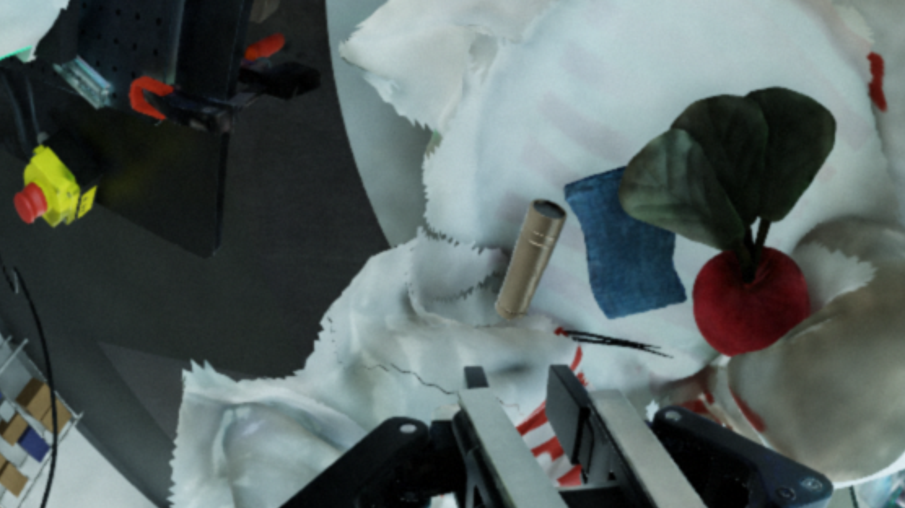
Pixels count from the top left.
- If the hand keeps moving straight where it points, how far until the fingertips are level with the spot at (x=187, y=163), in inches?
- 8.6 inches.
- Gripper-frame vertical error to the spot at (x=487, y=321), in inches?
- Down by 1.4 inches.
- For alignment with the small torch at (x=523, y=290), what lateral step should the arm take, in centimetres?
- Right by 3.4 centimetres.
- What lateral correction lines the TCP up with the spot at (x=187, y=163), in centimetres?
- Left by 24.9 centimetres.
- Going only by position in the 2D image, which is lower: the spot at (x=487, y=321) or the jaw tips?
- The jaw tips.
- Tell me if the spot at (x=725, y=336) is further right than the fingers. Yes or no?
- Yes.
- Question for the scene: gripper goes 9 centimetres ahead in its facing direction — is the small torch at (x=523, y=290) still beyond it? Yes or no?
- Yes.
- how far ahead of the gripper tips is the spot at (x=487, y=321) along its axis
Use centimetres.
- 21.0 centimetres.
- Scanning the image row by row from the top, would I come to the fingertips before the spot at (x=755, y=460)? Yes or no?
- Yes.
